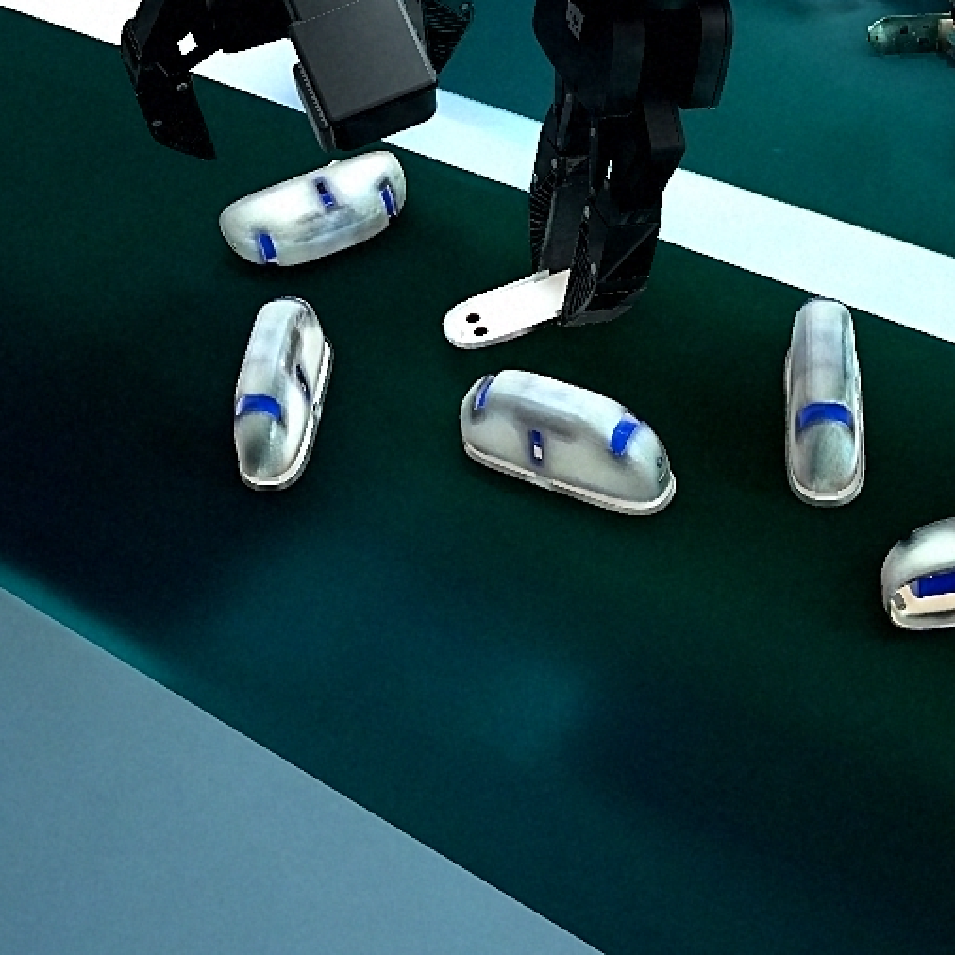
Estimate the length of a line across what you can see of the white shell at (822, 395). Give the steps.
Real size ≈ 2.8 cm
Edges: (788, 395), (856, 395)
Apparent size = 856 - 788 = 68 px
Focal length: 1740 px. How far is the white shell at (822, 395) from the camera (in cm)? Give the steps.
Depth = focal length * real size / apparent size = 1740 * 2.8 / 68 = 71.6 cm
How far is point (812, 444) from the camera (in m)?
0.703
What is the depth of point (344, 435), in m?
0.791
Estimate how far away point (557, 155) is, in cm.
77.2
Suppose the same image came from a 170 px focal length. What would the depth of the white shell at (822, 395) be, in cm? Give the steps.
Depth = focal length * real size / apparent size = 170 * 2.8 / 68 = 7.0 cm
